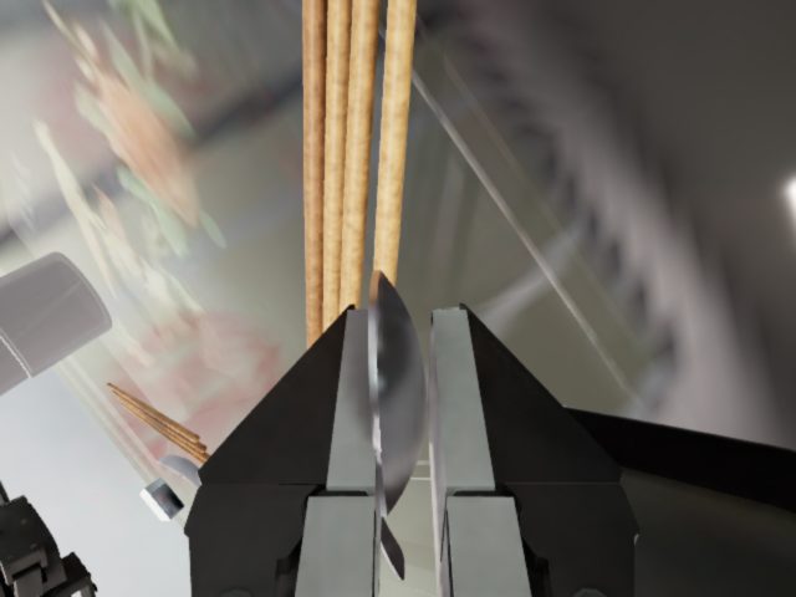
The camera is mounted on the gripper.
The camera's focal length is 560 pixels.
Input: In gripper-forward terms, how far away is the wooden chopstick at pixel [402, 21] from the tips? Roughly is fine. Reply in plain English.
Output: Ignoring sideways offset, the wooden chopstick at pixel [402, 21] is ahead of the fingertips along the tool axis by 4 centimeters.
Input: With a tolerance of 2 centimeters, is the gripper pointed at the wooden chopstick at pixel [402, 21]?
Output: nope
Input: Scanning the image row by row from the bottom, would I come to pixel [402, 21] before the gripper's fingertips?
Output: Nope.
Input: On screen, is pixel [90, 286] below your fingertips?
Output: Nope.
